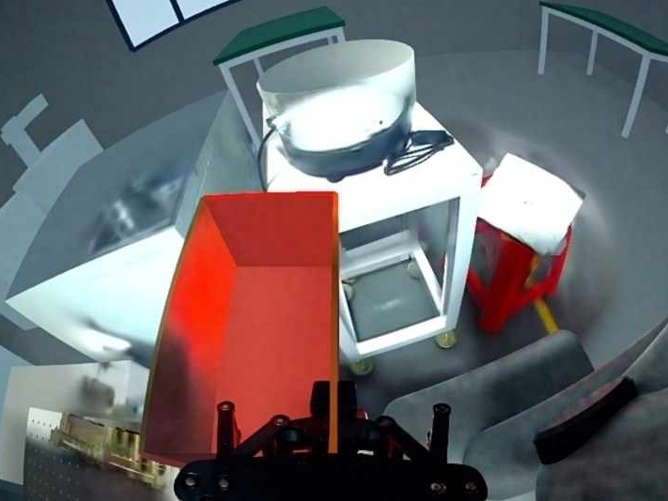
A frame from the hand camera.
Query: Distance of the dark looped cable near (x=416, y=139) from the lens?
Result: 48.5cm
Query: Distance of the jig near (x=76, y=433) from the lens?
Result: 25.2cm
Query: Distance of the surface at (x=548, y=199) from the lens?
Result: 73.3cm
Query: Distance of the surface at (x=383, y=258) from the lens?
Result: 111.0cm
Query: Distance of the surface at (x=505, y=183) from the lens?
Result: 80.6cm
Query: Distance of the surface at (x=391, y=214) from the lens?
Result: 47.1cm
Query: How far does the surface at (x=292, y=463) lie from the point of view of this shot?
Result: 7.6cm
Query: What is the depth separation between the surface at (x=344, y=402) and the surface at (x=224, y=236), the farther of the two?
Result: 10.6cm
